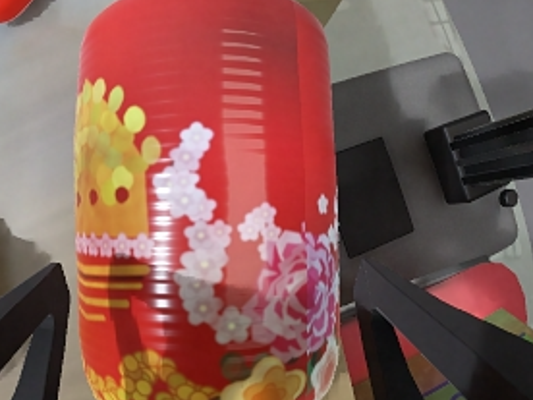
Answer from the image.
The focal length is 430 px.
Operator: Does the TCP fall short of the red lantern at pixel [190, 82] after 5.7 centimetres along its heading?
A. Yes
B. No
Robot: B
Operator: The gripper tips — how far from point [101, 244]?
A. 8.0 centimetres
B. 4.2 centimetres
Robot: B
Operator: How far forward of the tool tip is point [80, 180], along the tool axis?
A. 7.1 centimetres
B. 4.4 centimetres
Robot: B
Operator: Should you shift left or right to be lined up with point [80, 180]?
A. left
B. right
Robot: A
